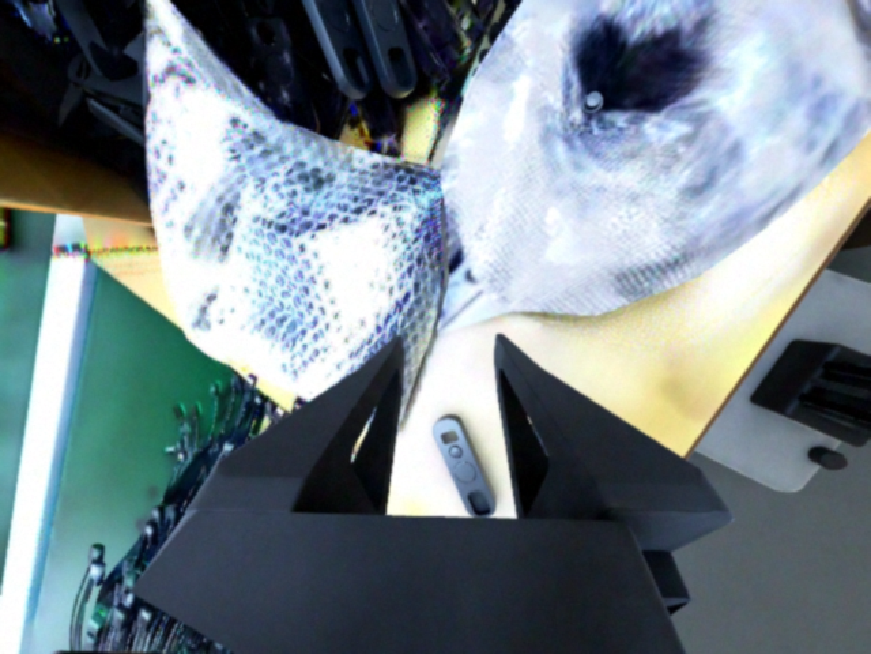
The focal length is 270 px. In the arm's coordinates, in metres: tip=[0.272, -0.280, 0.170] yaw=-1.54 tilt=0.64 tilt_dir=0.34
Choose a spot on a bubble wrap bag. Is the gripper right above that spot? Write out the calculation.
Bubble wrap bag: pixel (304, 258)
Spot straight below the gripper: (479, 326)
Gap right in the image ≈ -0.114 m
Gap up in the image ≈ 0.054 m
Image right, in the arm's axes = (cos(yaw), sin(yaw)) = (cos(-1.54), sin(-1.54)) = (0.031, -1.000)
Image up, in the arm's axes = (-sin(yaw), cos(yaw)) = (1.000, 0.031)
Move = gap right · image right + gap up · image up = -0.114 · (0.031, -1.000) + 0.054 · (1.000, 0.031) = (0.050, 0.116) m
Goal = tip + move = (0.272, -0.280) + (0.050, 0.116) = (0.322, -0.164) m
Length of the move = √(0.050² + 0.116²) = 0.126 m
Lined up (within 0.02 m)? 0.126 ≥ 0.02, so no
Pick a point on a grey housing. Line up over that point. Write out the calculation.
Grey housing: pixel (466, 476)
Spot straight below the gripper: (479, 326)
Gap right in the image ≈ -0.012 m
Gap up in the image ≈ -0.129 m
Image right, in the arm's axes = (cos(yaw), sin(yaw)) = (cos(-1.54), sin(-1.54)) = (0.031, -1.000)
Image up, in the arm's axes = (-sin(yaw), cos(yaw)) = (1.000, 0.031)
Move = gap right · image right + gap up · image up = -0.012 · (0.031, -1.000) + (-0.129) · (1.000, 0.031) = (-0.129, 0.008) m
Goal = tip + move = (0.272, -0.280) + (-0.129, 0.008) = (0.143, -0.272) m
Length of the move = √((-0.129)² + 0.008²) = 0.129 m
Already lined up (within 0.02 m)? 0.129 ≥ 0.02, so no
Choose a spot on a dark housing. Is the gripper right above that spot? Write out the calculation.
Dark housing: pixel (398, 81)
Spot straight below the gripper: (479, 326)
Gap right in the image ≈ -0.052 m
Gap up in the image ≈ 0.182 m
Image right, in the arm's axes = (cos(yaw), sin(yaw)) = (cos(-1.54), sin(-1.54)) = (0.031, -1.000)
Image up, in the arm's axes = (-sin(yaw), cos(yaw)) = (1.000, 0.031)
Move = gap right · image right + gap up · image up = -0.052 · (0.031, -1.000) + 0.182 · (1.000, 0.031) = (0.180, 0.058) m
Goal = tip + move = (0.272, -0.280) + (0.180, 0.058) = (0.452, -0.222) m
Length of the move = √(0.180² + 0.058²) = 0.189 m
Lined up (within 0.02 m)? 0.189 ≥ 0.02, so no
